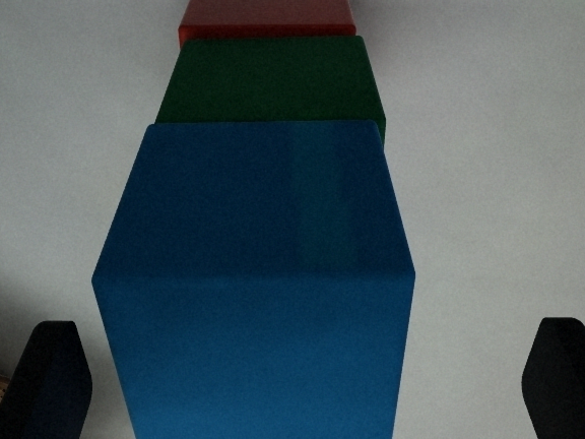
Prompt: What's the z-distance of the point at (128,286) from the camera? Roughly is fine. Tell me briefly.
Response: 9 centimetres or so.

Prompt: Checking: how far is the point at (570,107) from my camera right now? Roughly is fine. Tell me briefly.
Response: Approximately 24 centimetres.

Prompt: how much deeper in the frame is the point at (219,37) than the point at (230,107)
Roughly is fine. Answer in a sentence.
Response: I'd say 3 centimetres.

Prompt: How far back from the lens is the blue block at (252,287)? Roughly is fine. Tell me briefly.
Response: Roughly 9 centimetres.

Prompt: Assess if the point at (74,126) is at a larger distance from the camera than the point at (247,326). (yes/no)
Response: yes

